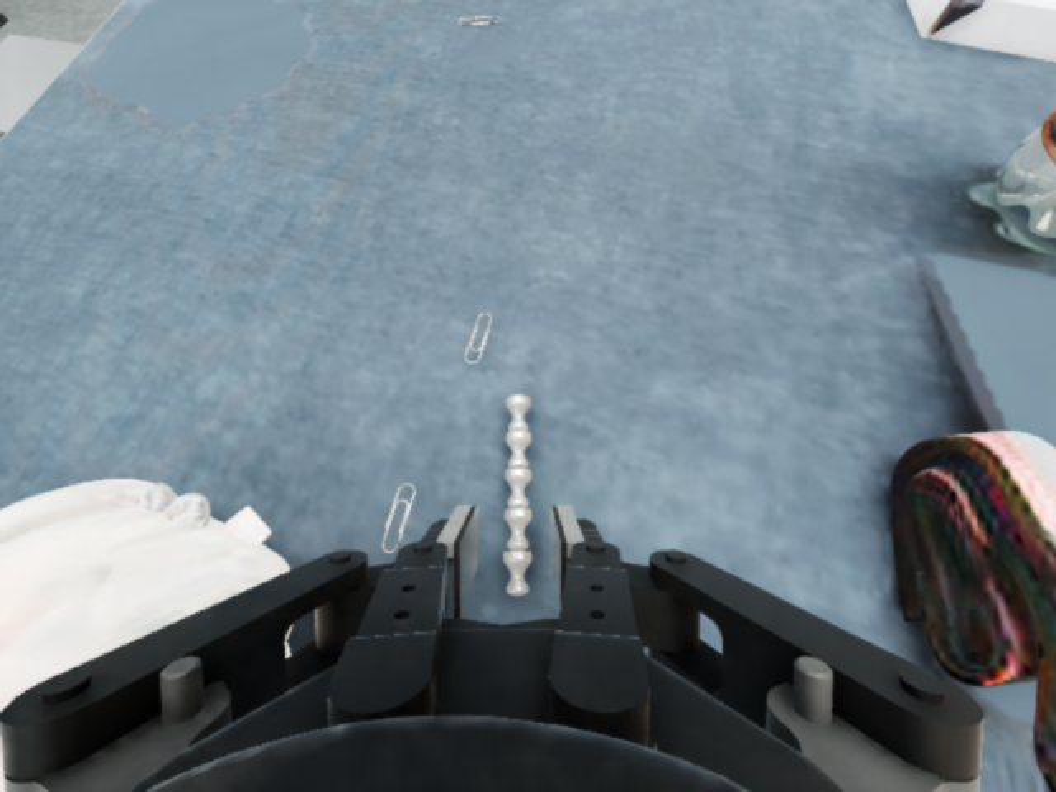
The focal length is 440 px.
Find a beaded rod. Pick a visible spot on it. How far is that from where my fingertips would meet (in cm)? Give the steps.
Where the fingertips would meet: at (514, 540), depth: about 14.9 cm
Beaded rod: at (515, 560), depth: about 16.8 cm
Forward = object depth - fingertip depth = 16.8 - 14.9 = 1.9 cm
Right of the fingertips: about 0.0 cm
Down from the fingertips: about 1.4 cm
Straight-line distance = sqrt(forward^2 + right^2 + down^2) = sqrt(1.9^2 + 0.0^2 + 1.4^2) = 2.4 cm
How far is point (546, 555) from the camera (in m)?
0.179
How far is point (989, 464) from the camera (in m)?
0.145
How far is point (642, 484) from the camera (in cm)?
18.9
